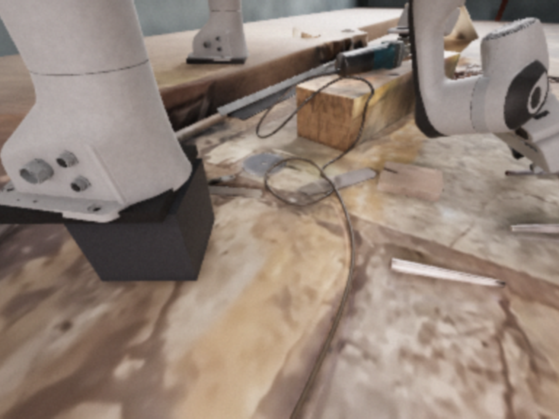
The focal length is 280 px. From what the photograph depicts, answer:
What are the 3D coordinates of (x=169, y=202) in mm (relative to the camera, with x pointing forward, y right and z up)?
(342, -134, 8)

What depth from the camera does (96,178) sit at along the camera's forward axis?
1.006 feet

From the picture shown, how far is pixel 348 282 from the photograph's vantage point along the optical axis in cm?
39.3

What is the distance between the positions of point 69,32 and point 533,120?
65.3cm

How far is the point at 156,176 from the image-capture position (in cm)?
33.3

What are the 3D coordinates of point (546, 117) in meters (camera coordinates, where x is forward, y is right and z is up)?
(0.458, 0.449, 0.155)

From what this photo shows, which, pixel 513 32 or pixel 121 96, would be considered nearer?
pixel 121 96

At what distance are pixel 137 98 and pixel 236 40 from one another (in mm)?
829

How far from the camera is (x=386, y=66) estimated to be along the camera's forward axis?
0.795 metres

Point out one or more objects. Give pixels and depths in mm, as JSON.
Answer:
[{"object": "power cord", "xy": [315, 373], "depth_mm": 306}]

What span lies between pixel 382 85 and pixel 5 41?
147.4cm

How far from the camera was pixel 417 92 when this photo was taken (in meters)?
0.499

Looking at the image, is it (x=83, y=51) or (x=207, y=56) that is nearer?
(x=83, y=51)

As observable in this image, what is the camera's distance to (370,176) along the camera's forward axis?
60.9 cm

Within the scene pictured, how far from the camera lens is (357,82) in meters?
0.734

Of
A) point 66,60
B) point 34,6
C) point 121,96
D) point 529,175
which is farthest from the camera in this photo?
point 529,175

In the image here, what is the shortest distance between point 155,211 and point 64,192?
4.49 inches

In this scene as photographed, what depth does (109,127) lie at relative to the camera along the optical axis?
28.5cm
